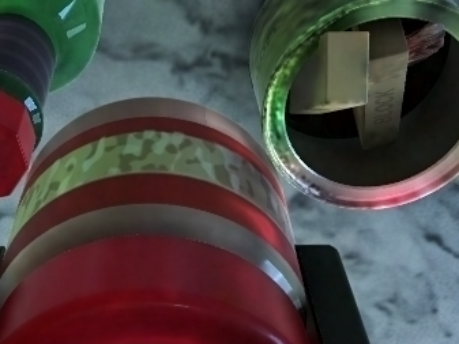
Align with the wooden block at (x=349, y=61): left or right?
right
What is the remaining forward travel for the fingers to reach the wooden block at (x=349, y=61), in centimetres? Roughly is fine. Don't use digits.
sixteen centimetres
